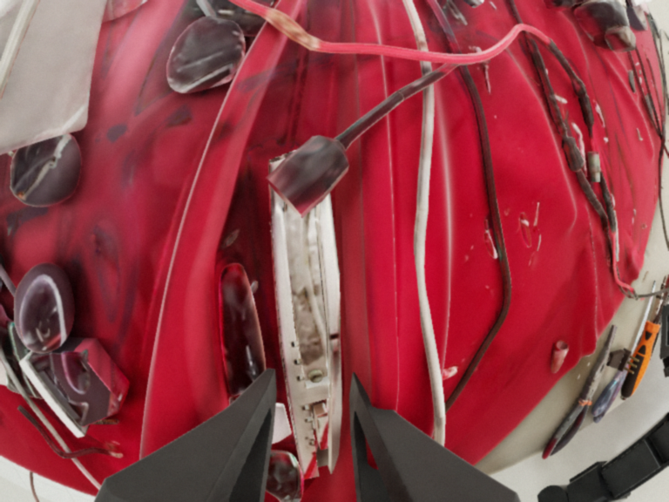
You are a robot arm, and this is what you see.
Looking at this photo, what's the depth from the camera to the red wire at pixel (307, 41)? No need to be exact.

approx. 7 cm

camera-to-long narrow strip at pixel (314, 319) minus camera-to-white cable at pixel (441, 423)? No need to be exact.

approx. 3 cm

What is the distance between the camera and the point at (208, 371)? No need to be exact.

approx. 9 cm

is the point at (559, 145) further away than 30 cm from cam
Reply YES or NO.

NO

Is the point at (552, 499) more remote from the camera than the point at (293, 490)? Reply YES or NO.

YES

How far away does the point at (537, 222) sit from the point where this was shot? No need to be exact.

approx. 15 cm

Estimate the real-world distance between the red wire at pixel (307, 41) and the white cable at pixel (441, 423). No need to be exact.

approx. 12 cm

